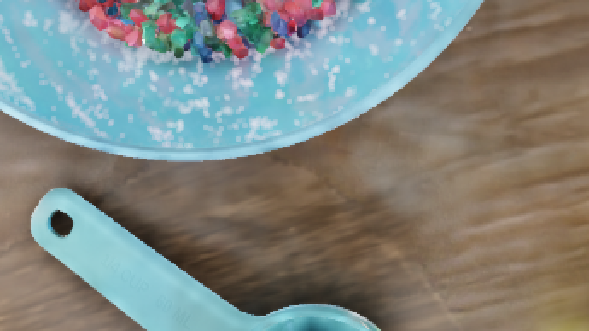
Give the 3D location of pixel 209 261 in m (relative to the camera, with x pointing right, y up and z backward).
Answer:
(-0.030, -0.034, -0.249)

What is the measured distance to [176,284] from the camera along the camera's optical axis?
22.7 cm

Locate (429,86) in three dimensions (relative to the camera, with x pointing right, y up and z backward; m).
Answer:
(0.046, 0.027, -0.241)

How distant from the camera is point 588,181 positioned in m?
0.244

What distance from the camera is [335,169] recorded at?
245 millimetres

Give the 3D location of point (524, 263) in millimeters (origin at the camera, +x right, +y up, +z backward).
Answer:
(81, -34, -247)

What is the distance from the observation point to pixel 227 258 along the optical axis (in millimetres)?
249

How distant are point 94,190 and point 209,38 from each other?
7.0cm

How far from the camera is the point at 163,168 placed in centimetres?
24.6

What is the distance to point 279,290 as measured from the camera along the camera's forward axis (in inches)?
9.85

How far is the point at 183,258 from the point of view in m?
0.249

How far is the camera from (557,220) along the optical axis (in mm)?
245

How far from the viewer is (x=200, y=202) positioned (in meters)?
0.247

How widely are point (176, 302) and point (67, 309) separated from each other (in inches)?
1.99

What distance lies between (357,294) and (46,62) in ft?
0.420

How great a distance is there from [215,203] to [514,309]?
0.111m
